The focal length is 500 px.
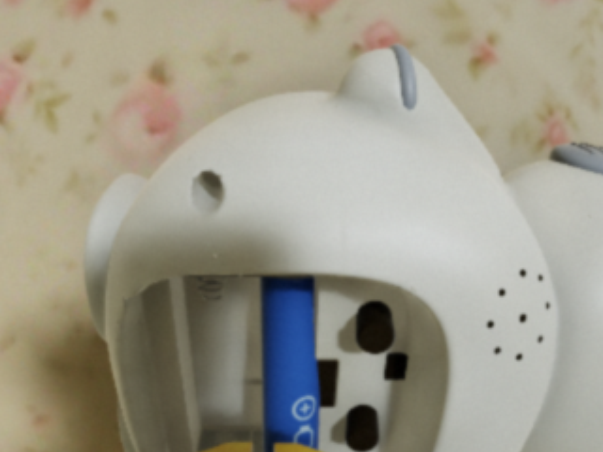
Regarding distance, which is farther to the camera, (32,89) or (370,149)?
(32,89)

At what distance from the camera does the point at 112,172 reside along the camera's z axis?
156 mm

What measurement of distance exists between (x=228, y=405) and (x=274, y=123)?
0.256ft

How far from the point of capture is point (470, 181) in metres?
0.090

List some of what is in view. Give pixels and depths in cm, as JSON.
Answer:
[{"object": "blue battery", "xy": [287, 360], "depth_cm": 10.5}]

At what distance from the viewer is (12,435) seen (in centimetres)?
18.6

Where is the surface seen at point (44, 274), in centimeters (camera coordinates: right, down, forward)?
(-9.4, 1.6, 16.4)

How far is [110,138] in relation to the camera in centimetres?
15.2

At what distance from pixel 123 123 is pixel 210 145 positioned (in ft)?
0.226

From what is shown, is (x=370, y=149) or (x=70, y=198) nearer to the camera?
(x=370, y=149)

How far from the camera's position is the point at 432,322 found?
0.089m

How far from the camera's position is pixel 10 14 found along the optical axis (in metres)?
0.132

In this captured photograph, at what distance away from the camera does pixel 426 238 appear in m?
0.083

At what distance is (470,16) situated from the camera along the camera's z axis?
151mm

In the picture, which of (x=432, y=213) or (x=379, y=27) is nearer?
(x=432, y=213)

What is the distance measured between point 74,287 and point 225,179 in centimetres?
11.1

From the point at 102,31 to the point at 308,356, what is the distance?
0.115m

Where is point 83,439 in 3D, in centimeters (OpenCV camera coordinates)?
(-9.7, 9.5, 19.2)
